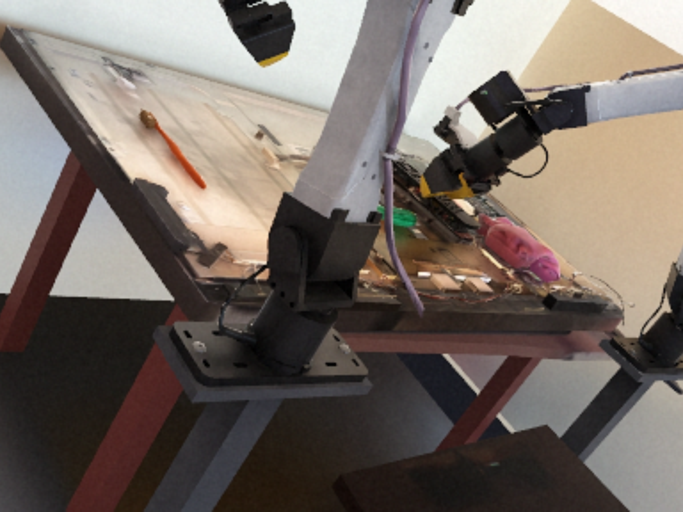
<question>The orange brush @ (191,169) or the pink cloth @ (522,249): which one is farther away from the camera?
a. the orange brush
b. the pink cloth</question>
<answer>b</answer>
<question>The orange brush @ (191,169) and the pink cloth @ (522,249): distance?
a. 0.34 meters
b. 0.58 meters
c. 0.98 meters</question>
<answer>b</answer>
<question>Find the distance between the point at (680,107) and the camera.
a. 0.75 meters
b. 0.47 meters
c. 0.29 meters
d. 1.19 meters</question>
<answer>d</answer>
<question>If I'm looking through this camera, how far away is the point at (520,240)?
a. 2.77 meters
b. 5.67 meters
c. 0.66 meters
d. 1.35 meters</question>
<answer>d</answer>
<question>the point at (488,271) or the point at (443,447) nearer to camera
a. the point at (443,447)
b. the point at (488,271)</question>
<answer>b</answer>
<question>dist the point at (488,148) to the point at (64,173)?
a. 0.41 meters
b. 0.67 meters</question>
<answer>b</answer>
